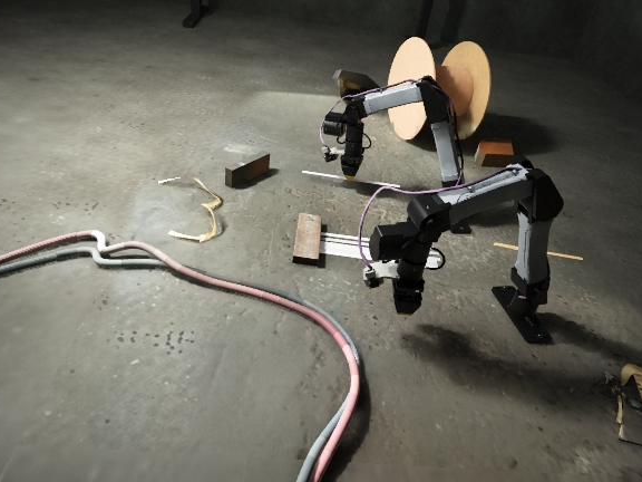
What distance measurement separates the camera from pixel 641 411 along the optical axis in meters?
1.028

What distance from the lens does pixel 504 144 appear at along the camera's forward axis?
6.707 feet

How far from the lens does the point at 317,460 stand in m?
0.817

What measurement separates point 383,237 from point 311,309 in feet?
0.980

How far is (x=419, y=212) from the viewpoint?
3.058 ft

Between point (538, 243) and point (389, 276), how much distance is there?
13.64 inches

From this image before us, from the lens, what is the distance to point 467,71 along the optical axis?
2.002m

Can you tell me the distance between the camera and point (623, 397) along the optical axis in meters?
1.052

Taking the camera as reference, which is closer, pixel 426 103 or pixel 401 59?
pixel 426 103

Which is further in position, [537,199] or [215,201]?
[215,201]

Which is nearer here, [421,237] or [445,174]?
[421,237]

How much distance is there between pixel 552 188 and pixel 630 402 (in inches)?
20.40

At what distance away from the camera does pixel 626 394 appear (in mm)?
1061

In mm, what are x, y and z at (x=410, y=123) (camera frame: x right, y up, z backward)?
(380, 498, -2001)

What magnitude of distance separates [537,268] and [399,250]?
0.377m

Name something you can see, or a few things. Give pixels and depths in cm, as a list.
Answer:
- reddish-brown rectangular block (305,239): 133.9 cm

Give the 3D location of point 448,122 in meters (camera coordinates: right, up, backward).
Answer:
(0.380, 0.353, -1.405)

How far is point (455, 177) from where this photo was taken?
148.9cm
